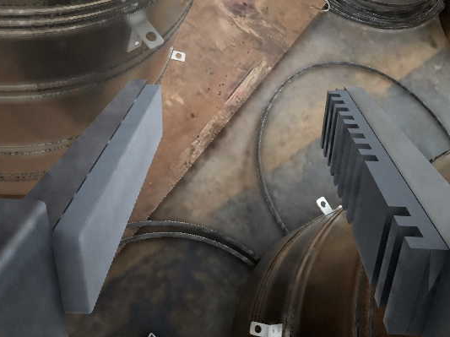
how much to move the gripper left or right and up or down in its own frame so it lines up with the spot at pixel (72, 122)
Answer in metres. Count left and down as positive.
0.166, 0.137
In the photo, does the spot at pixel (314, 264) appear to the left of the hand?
No
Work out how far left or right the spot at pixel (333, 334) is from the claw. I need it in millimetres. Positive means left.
-89
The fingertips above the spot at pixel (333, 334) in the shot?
Yes
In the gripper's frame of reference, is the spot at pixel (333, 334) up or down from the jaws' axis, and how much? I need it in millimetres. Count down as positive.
279
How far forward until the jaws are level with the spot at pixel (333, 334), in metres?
0.206
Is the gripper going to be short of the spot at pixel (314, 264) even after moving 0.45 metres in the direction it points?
No
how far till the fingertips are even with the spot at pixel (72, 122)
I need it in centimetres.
32.8
